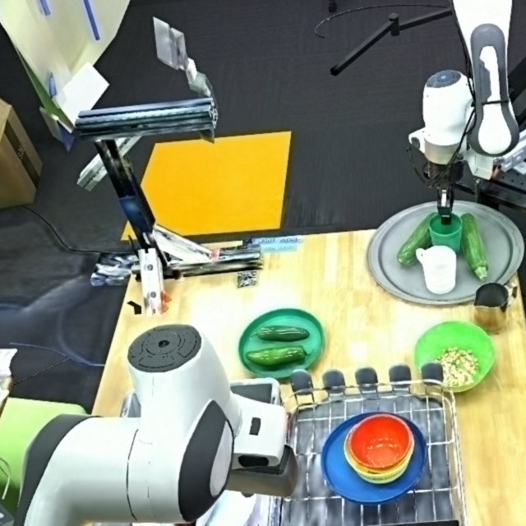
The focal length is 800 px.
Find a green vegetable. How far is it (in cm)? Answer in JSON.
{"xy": [292, 354], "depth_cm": 163.9}
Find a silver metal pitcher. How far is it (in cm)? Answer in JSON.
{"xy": [485, 307], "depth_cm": 160.8}
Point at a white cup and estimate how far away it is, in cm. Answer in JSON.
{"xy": [437, 258], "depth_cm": 176.0}
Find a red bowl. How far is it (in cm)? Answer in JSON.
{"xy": [375, 451], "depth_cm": 140.3}
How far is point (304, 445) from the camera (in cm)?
150.0
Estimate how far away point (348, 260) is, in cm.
185.6
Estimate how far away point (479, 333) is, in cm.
159.5
